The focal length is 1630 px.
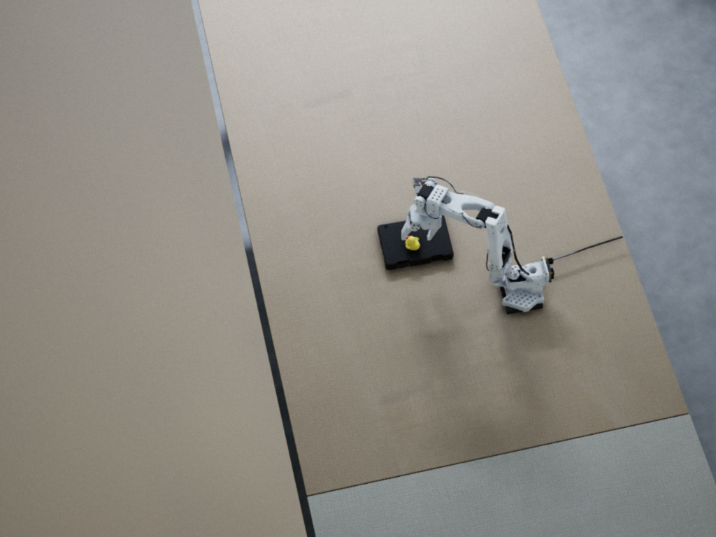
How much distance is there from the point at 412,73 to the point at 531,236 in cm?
53.2

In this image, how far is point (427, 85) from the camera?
382.1 cm

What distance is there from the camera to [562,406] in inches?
132.07

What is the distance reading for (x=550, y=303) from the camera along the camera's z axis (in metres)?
3.489

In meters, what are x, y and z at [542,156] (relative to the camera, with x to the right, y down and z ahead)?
(0.419, -0.253, 3.697)

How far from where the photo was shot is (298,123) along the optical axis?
3.776 m

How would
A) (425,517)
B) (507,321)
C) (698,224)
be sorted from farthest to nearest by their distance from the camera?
(698,224) > (507,321) > (425,517)

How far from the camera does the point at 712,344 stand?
426.3 centimetres

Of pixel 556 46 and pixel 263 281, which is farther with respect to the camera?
pixel 556 46

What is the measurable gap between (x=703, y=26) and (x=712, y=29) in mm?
26

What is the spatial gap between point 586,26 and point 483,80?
1.145 metres

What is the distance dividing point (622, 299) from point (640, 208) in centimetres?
106.4

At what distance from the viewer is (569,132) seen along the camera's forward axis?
3.731 metres

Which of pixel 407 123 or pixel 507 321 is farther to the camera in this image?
pixel 407 123

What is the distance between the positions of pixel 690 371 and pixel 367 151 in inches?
43.82

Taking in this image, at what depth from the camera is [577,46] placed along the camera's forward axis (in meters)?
4.822

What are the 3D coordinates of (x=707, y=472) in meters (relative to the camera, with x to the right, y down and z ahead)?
(0.699, 0.408, 3.262)

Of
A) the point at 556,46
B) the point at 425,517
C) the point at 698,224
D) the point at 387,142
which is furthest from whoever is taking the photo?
the point at 556,46

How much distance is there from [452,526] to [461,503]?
5.2 cm

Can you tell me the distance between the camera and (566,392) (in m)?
3.371

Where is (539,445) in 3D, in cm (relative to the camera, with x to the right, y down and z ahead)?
(36.8, 35.9, 331.0)

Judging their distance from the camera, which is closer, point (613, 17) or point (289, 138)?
point (289, 138)

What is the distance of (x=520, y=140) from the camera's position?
146.61 inches
